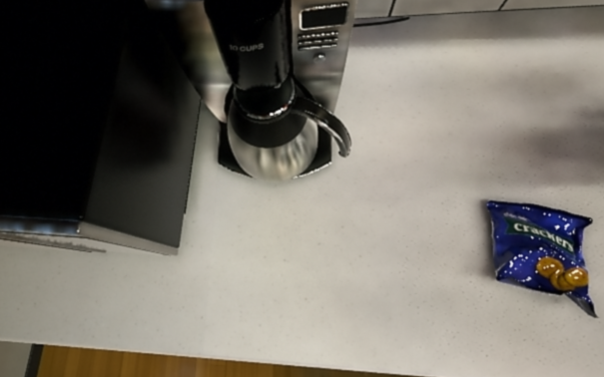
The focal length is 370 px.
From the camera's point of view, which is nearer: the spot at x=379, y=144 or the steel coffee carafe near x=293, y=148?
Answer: The steel coffee carafe near x=293, y=148, I think.
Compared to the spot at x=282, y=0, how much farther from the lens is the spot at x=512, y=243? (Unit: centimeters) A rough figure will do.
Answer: Estimated 29 cm.
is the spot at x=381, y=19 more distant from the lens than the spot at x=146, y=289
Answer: yes
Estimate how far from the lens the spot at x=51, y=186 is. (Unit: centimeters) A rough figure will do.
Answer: 32 cm from the camera.
